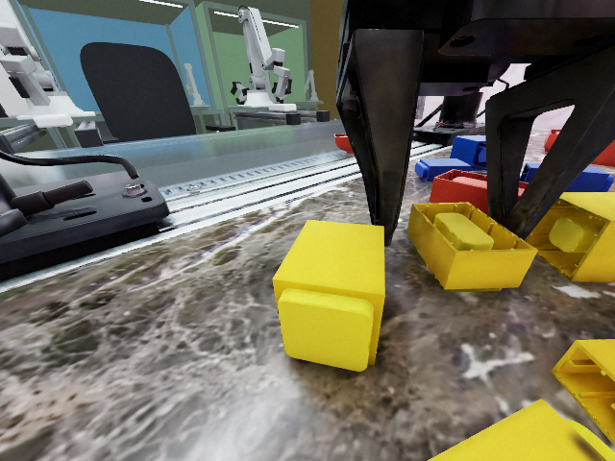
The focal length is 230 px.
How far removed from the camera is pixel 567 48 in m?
0.074

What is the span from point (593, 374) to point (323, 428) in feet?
0.274

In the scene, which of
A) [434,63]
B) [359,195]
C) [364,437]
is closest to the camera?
[364,437]

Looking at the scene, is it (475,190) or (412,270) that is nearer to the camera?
(412,270)

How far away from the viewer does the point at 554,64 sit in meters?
0.087

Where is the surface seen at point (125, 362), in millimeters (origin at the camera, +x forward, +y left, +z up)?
(84, 62, -45)

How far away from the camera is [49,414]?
71 mm

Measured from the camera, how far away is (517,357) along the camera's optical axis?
0.074 metres

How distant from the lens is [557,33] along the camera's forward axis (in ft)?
0.217

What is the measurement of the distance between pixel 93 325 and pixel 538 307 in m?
0.180

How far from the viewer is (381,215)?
0.098 meters

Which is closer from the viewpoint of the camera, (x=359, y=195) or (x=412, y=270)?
(x=412, y=270)

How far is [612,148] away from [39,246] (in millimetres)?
503

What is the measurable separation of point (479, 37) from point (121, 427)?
15.5 centimetres

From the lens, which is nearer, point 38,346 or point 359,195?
point 38,346

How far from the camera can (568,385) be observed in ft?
0.212

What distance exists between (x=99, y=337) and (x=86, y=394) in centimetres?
2.3

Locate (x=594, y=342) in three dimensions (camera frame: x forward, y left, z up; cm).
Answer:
(6.1, -8.0, -3.1)

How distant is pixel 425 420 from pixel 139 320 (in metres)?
0.108

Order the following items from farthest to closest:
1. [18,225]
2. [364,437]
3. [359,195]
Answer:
[359,195], [18,225], [364,437]

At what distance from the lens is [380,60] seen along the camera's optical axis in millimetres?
68

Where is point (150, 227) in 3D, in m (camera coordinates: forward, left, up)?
(0.165, 0.105, 0.002)

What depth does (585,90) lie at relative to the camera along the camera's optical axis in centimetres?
7.4
